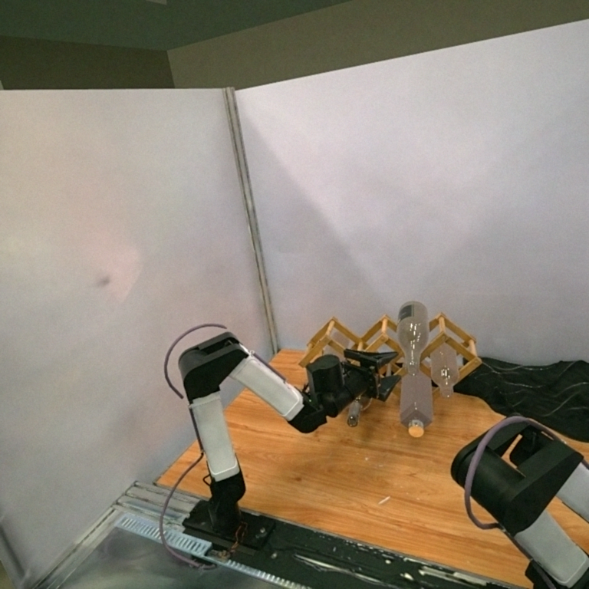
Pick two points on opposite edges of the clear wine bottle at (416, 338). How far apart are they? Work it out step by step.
Physical size: about 7.8 cm
Edges: (397, 338), (428, 338)
Size in pixels = 428 - 397 = 31 px
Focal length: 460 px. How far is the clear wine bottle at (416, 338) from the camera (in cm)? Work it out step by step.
Distance from the camera = focal length * physical size / size in pixels = 460 * 7.8 / 31 = 115.7 cm
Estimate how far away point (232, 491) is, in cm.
92.2
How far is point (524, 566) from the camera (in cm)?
81.4
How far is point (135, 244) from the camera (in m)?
1.146
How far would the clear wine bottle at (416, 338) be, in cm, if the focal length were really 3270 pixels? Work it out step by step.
Distance from the camera = focal length * physical size / size in pixels = 3270 * 7.8 / 31 = 822.8 cm
